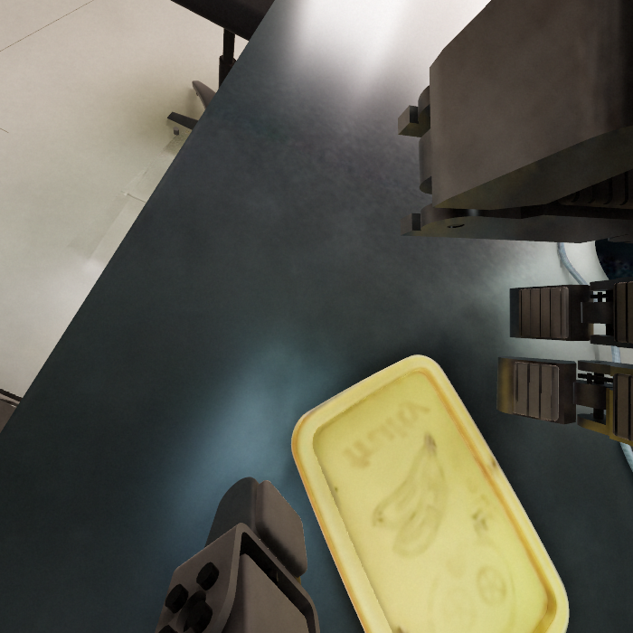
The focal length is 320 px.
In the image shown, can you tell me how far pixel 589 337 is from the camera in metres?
0.132

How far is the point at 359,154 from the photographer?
19.2cm

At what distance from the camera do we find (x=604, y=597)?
0.452 ft

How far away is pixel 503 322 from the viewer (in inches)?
6.99

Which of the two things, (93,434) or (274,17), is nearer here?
(93,434)

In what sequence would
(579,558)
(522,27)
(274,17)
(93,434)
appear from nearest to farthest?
(522,27), (93,434), (579,558), (274,17)

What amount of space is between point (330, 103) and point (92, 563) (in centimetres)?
24.6

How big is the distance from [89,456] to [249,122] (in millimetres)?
172

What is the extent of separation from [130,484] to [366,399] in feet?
0.288

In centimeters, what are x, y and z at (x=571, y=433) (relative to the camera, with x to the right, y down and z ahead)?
(12.9, 5.9, 16.4)

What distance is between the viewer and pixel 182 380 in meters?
0.118

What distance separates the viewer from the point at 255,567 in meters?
0.069

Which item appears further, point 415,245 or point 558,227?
point 415,245

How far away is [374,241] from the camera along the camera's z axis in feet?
0.560

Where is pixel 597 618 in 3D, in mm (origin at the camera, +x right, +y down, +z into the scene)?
(114, 123, 134)

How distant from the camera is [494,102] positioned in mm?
40

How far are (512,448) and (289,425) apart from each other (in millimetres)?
106
